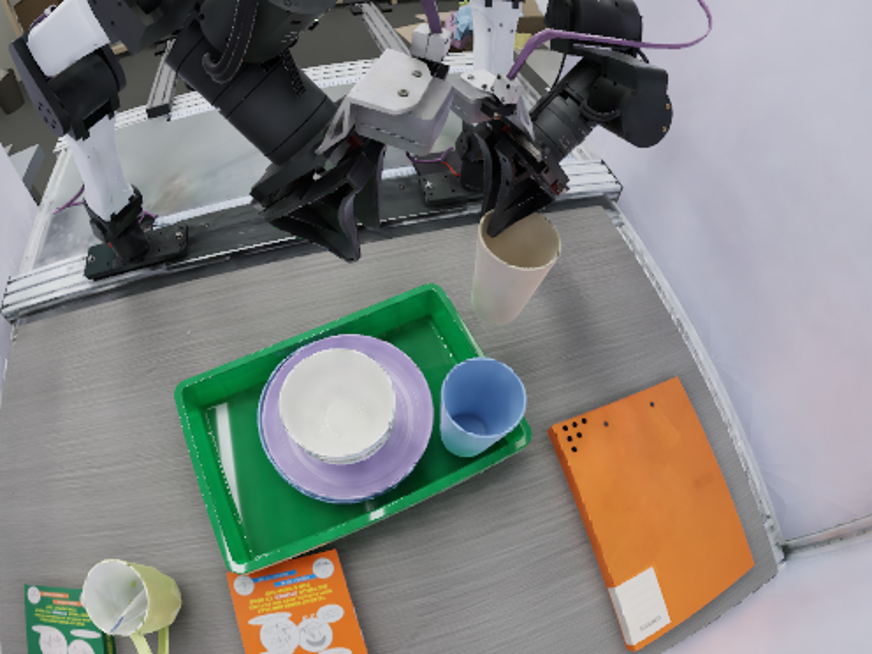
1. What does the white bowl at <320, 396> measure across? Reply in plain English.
The white bowl at <320, 396> has a width of 0.121 m.
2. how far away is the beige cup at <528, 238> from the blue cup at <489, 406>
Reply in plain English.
As the crow flies, the blue cup at <489, 406> to the beige cup at <528, 238> is 0.201 m.
